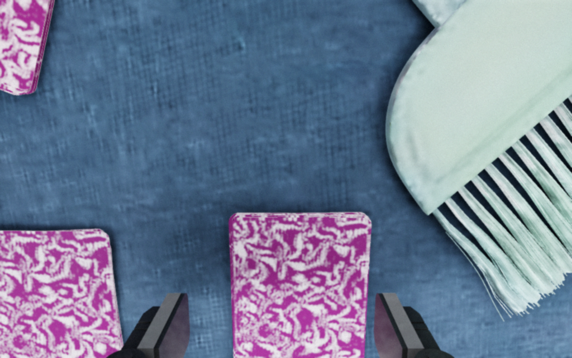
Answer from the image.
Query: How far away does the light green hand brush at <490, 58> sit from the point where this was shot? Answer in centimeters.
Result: 15.4 centimeters
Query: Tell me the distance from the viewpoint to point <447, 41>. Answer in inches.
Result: 6.0 inches
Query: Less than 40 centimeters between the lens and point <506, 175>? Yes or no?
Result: yes
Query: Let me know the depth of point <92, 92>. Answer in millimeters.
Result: 167 millimeters
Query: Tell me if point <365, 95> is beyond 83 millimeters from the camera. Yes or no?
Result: yes
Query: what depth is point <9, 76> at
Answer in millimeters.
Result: 160 millimeters
